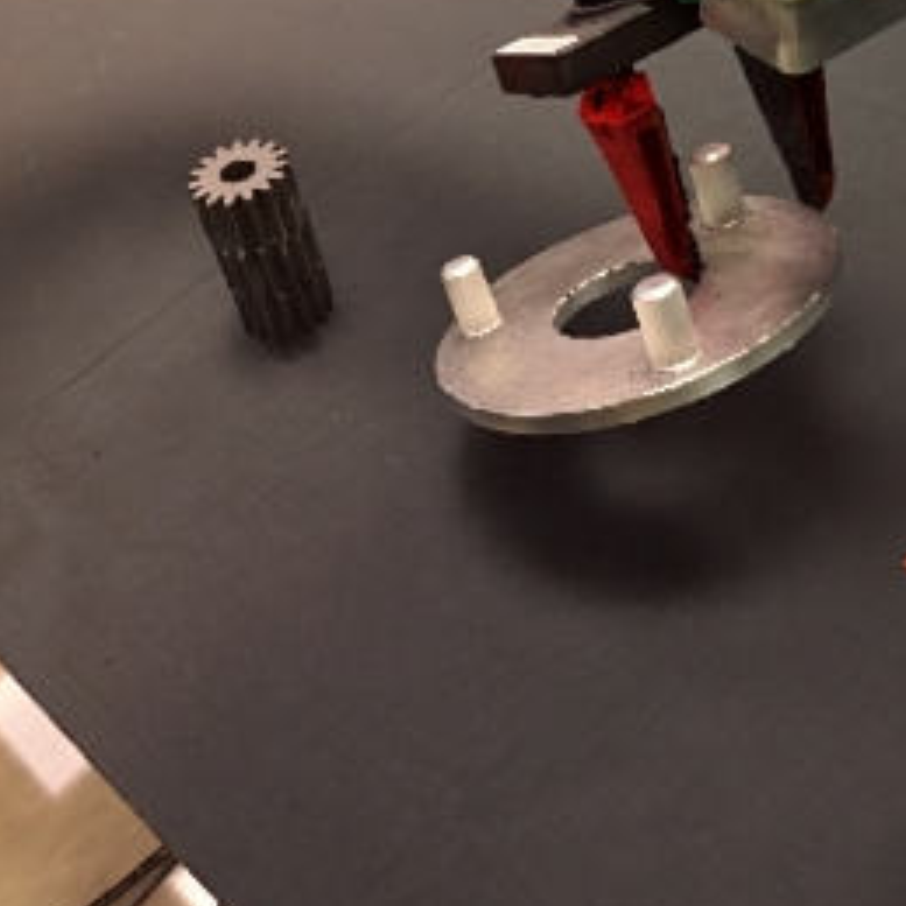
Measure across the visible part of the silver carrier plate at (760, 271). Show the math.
True span: about 13.8 cm
Edge pixels: (440, 390), (824, 217)
Apparent span = sqrt((824 - 440)^2 + (390 - 217)^2) = 421 px
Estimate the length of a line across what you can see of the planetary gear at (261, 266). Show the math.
True span: about 4.3 cm
Edge pixels: (226, 283), (317, 241)
Apparent span = sqrt((317 - 226)^2 + (283 - 241)^2) = 100 px
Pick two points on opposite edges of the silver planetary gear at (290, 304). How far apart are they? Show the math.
True span: about 4.2 cm
Edge pixels: (245, 325), (331, 287)
Apparent span = sqrt((331 - 245)^2 + (325 - 287)^2) = 94 px
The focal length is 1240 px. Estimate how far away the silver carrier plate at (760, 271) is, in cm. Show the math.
Depth = focal length * true span / apparent span = 1240 * 13.8 / 421 = 40.6 cm
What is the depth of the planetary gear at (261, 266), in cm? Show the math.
Depth = focal length * true span / apparent span = 1240 * 4.3 / 100 = 53.3 cm
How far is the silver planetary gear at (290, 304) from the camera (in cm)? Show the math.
Depth = focal length * true span / apparent span = 1240 * 4.2 / 94 = 55.4 cm
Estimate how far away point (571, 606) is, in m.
0.424
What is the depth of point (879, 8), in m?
0.312
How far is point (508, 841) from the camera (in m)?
0.377
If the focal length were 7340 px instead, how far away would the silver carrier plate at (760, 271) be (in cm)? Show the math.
Depth = focal length * true span / apparent span = 7340 * 13.8 / 421 = 240.6 cm
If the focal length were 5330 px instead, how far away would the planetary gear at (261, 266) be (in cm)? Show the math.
Depth = focal length * true span / apparent span = 5330 * 4.3 / 100 = 229.2 cm
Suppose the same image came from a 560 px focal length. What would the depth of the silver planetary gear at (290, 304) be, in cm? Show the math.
Depth = focal length * true span / apparent span = 560 * 4.2 / 94 = 25.0 cm
